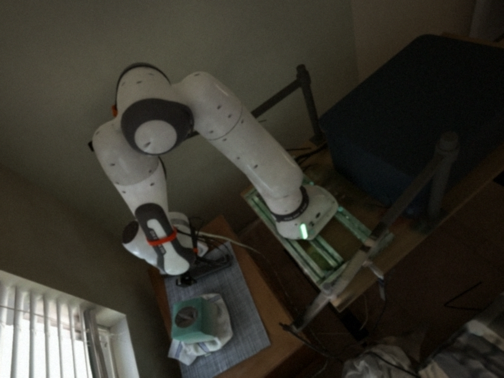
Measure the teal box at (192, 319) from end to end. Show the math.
Physical size ~ 15.3 cm
Endpoints: (172, 318), (216, 321)
Size in pixels = sqrt((216 - 172)**2 + (321 - 318)**2) = 44 px
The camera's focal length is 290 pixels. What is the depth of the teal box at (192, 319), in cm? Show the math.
Distance from the camera = focal length * physical size / size in pixels = 290 * 15.3 / 44 = 100.8 cm
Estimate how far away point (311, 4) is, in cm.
126.7
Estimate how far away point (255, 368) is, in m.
0.934
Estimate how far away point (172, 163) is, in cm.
138.9
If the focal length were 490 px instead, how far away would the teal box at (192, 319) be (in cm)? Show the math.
Distance from the camera = focal length * physical size / size in pixels = 490 * 15.3 / 44 = 170.4 cm
